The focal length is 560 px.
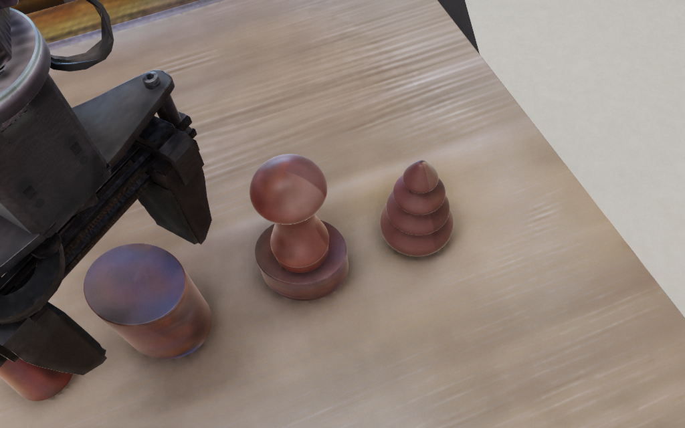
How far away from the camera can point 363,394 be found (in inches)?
8.95

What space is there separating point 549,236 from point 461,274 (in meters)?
0.05

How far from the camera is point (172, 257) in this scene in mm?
222

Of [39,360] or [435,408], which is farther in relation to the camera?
[435,408]

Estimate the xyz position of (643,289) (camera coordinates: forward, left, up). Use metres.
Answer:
(0.244, -0.132, -0.033)

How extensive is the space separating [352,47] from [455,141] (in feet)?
0.31

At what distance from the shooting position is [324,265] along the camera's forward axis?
0.789 feet

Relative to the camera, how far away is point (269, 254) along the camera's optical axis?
245 mm

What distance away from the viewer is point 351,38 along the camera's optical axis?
34.3 cm

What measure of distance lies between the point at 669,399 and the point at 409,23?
246 mm

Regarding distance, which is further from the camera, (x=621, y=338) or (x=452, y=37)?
(x=452, y=37)

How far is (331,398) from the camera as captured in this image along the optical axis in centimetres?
22.7

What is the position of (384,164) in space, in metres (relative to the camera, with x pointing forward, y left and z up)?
(0.289, -0.022, 0.026)

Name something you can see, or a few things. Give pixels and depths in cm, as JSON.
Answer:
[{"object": "cylinder", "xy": [119, 277], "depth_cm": 21.8}]

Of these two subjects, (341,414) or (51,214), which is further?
(341,414)

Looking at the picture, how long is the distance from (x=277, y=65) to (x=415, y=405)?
211 mm

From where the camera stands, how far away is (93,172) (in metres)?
0.16

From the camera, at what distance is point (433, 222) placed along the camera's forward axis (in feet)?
0.79
